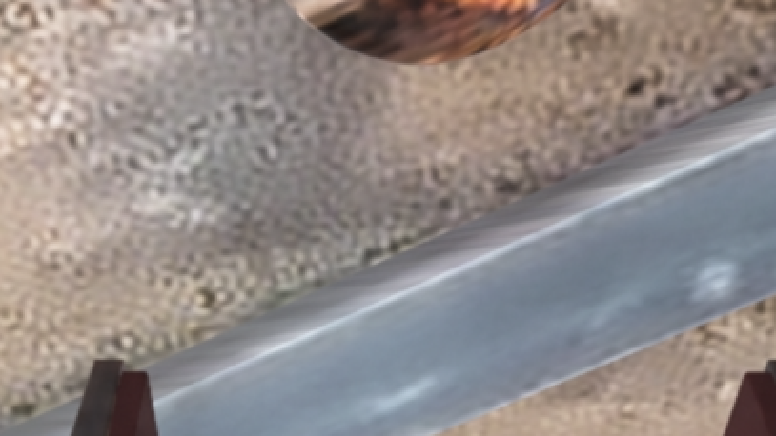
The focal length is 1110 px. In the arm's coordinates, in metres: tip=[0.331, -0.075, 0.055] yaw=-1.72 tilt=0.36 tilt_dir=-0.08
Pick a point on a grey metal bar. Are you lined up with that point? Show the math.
Grey metal bar: at (551, 317)
Where the gripper would land: (412, 181)
Error right in the picture ≈ 0.029 m
Error up in the picture ≈ -0.023 m
Picture right, in the arm's axes = (cos(yaw), sin(yaw)) = (cos(-1.72), sin(-1.72)) = (-0.149, -0.989)
Picture up, in the arm's axes = (-sin(yaw), cos(yaw)) = (0.989, -0.149)
Move = error right · picture right + error up · picture up = 0.029 · (-0.149, -0.989) + (-0.023) · (0.989, -0.149) = (-0.027, -0.025) m
Target = tip + move = (0.331, -0.075) + (-0.027, -0.025) = (0.304, -0.100) m
Distance to move = √((-0.027)² + (-0.025)²) = 0.037 m
Lined up (within 0.02 m)? 0.037 ≥ 0.02, so no
